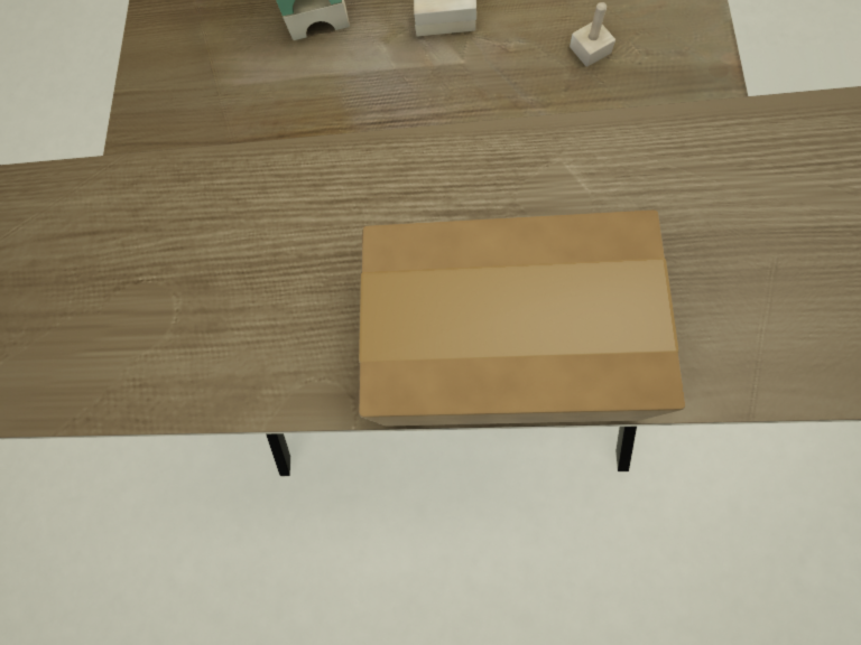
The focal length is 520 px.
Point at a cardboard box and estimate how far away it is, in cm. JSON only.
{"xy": [469, 328], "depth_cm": 24.8}
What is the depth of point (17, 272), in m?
0.354
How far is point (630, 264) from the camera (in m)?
0.248
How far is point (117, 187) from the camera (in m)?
0.364
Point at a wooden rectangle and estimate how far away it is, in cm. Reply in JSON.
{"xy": [445, 29], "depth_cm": 52.4}
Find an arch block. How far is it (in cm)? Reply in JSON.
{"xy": [302, 15], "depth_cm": 51.8}
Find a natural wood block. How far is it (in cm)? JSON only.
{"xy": [583, 47], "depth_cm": 49.1}
